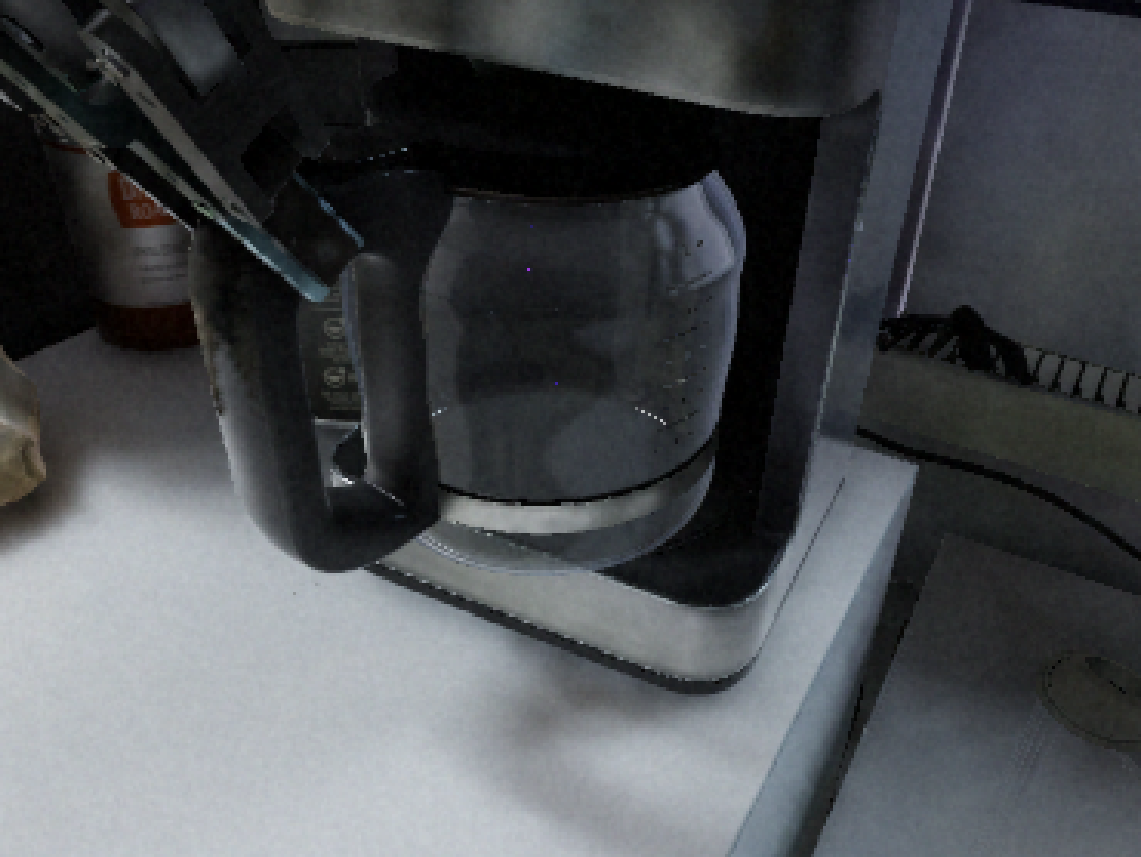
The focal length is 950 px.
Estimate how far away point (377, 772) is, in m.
0.338
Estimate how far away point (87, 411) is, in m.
0.507
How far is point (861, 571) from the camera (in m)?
0.446
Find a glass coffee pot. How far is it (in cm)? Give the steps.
Position in the image: (513, 245)
Edge pixels: (194, 312), (736, 321)
Span in pixels = √((736 − 194)² + (321 − 312)²) = 542 px
Real span ≈ 16.9 cm
Depth = focal length × real span ÷ span in pixels = 950 × 16.9 ÷ 542 = 29.6 cm
